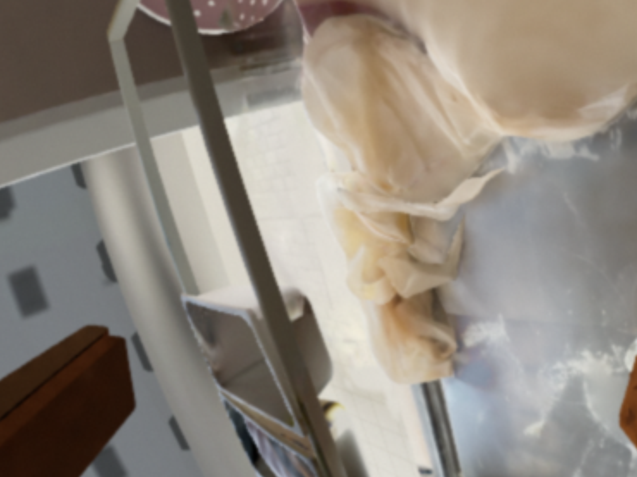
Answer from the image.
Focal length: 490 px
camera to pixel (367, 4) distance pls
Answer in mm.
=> 542 mm
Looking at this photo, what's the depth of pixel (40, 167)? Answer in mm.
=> 577 mm
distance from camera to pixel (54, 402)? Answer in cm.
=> 4.8 cm
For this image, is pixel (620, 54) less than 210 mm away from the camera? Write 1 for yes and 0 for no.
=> 0
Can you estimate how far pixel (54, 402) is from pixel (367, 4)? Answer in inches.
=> 23.0 in
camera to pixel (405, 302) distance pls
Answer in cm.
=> 74.2 cm
